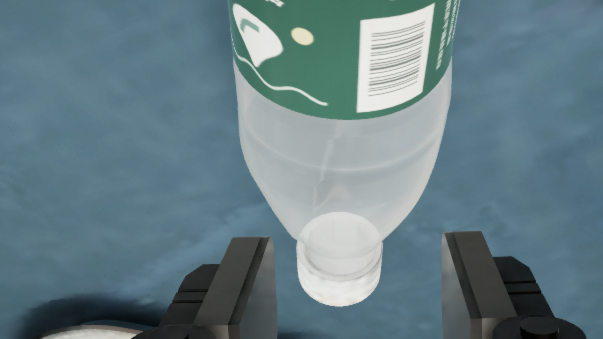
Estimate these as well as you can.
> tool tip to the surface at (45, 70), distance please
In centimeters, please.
18.3
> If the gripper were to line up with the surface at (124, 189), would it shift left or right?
left
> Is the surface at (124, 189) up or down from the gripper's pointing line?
down
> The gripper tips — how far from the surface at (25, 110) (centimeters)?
19.7
